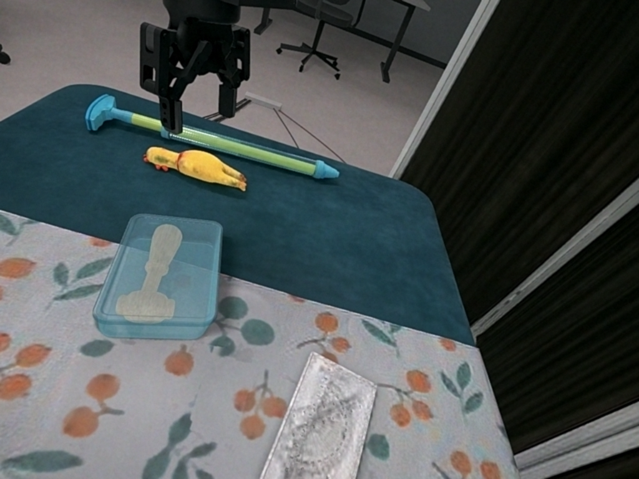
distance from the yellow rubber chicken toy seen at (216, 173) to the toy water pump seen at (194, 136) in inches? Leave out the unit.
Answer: 4.3
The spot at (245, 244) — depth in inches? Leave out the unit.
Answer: 18.6
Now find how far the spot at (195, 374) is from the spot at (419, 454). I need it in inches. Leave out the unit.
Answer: 9.1
